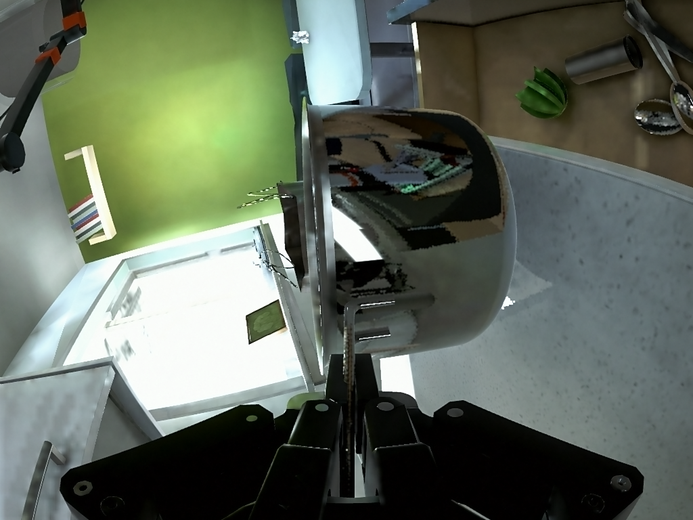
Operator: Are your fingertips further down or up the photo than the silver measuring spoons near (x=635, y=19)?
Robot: Down.
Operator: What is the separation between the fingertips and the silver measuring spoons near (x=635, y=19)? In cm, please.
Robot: 37.2 cm.
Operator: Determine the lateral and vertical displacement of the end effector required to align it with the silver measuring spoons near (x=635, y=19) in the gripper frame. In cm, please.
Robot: Right by 26.0 cm, up by 25.6 cm.
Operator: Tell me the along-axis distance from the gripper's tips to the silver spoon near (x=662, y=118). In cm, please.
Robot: 8.4 cm.
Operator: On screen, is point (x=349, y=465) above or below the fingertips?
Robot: Below.
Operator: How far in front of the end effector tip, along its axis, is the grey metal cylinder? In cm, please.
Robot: 9.8 cm.
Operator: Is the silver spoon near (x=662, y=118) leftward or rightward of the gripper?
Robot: Right.
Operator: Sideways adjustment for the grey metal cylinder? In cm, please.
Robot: Right by 24.1 cm.
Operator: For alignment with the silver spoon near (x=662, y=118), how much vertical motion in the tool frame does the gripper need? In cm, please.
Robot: Up by 16.6 cm.
